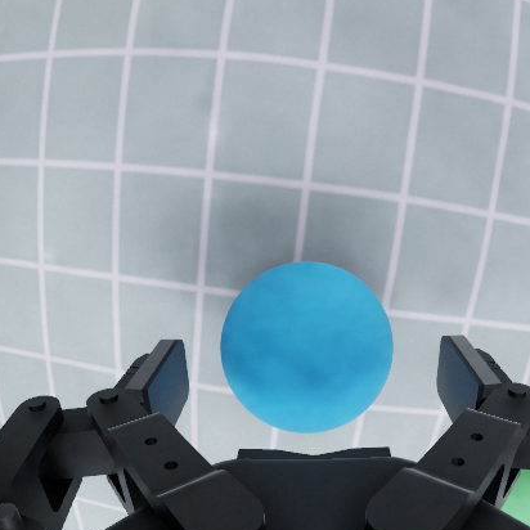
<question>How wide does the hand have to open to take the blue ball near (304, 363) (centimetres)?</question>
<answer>5.6 cm</answer>
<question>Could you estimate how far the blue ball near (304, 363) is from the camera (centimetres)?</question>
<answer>13.0 cm</answer>
